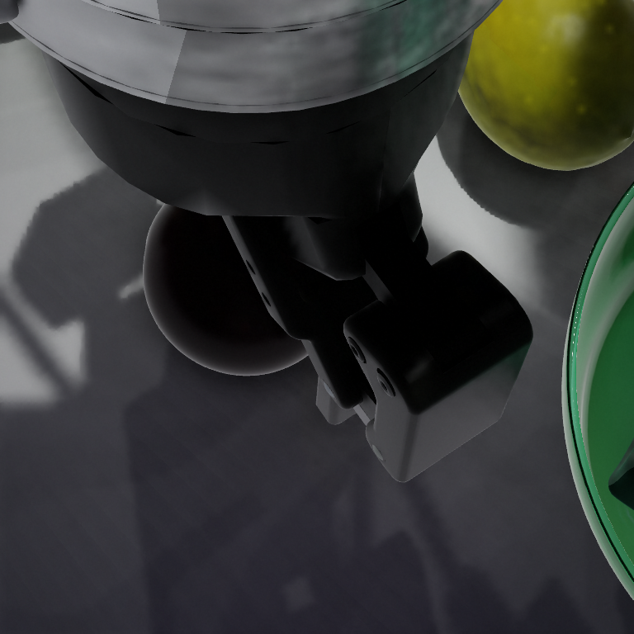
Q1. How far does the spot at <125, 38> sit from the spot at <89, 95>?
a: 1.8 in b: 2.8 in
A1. a

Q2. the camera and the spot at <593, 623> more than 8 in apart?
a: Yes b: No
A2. a

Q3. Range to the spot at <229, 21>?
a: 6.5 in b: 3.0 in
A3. a

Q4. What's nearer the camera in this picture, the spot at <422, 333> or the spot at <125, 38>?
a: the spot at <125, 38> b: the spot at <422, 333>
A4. a

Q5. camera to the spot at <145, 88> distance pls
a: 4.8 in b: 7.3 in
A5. b

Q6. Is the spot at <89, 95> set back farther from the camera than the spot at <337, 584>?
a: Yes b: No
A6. b

